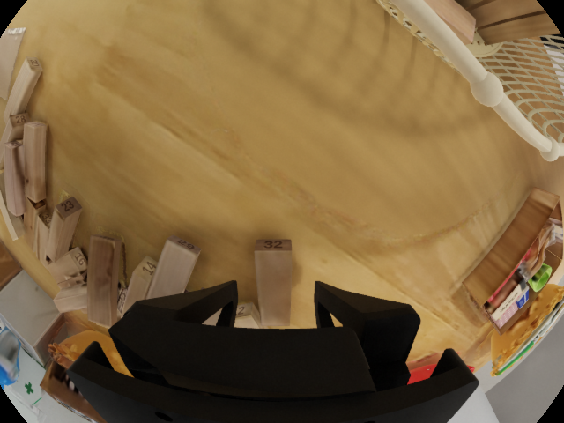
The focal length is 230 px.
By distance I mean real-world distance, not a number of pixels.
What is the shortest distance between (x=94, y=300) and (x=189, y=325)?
0.429 ft

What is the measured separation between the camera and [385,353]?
0.059 meters

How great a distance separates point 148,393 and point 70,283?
0.696 ft

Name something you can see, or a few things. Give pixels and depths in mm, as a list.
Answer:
- cream basket [431,28]: 35 mm
- wooden block [97,278]: 119 mm

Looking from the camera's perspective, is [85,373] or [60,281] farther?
[60,281]

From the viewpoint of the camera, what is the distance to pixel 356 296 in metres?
0.082

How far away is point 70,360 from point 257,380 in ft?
0.929

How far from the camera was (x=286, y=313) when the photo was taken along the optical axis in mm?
146

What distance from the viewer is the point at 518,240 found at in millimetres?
123

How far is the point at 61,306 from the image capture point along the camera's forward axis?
11.5 centimetres

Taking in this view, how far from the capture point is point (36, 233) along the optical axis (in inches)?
5.04

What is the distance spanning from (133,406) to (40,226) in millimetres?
210

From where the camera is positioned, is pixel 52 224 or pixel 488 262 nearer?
pixel 52 224

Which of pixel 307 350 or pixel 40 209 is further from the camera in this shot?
pixel 40 209

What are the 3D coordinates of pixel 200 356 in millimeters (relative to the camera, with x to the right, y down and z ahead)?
(-20, 35, 45)

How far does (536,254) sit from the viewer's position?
123 millimetres

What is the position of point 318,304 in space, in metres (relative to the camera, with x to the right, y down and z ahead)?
(0.020, 0.052, 0.119)

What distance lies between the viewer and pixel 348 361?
0.135ft
